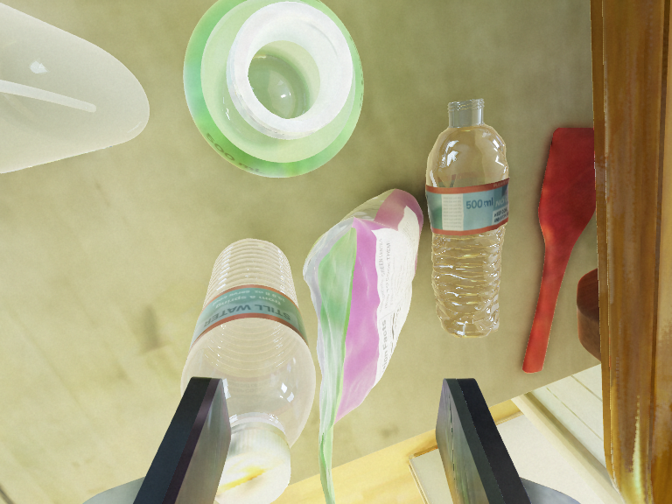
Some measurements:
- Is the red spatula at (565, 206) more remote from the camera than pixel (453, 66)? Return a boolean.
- true
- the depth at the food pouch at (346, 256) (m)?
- 0.12 metres
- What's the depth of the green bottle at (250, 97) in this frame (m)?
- 0.08 metres
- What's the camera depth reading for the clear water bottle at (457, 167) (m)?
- 0.28 metres
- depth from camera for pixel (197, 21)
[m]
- 0.25 metres
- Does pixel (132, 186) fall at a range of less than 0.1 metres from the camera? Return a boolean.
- false
